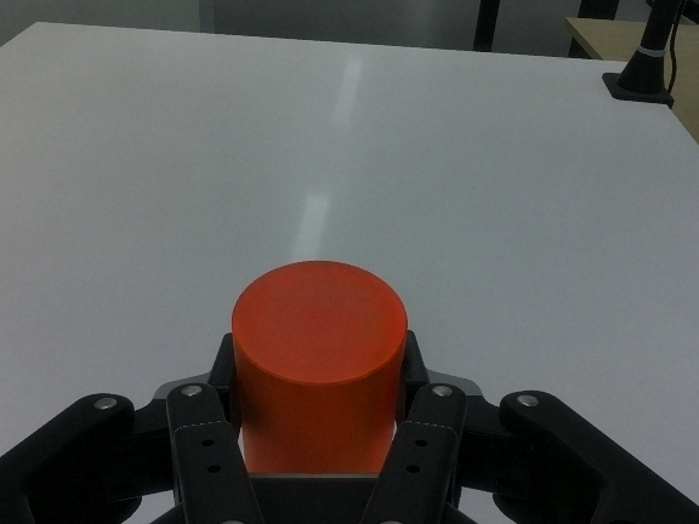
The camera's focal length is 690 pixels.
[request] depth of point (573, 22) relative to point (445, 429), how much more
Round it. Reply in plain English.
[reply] by 1.13m
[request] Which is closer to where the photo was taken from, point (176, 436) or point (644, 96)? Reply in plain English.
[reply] I'd say point (176, 436).
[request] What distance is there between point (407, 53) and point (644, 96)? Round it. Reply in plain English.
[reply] That's roughly 0.29m.
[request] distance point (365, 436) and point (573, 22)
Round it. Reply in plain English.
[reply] 1.25m
